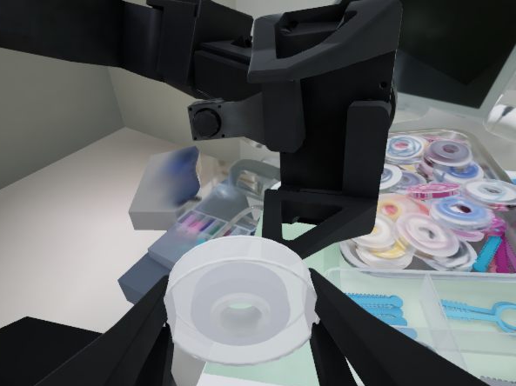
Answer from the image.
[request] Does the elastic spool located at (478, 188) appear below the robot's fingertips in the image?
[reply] no
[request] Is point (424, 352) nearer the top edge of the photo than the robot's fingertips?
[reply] no
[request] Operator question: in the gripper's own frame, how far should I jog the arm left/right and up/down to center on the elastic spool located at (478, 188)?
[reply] right 27.0 centimetres and down 7.2 centimetres
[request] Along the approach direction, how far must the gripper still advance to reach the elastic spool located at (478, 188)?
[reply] ~20.9 centimetres
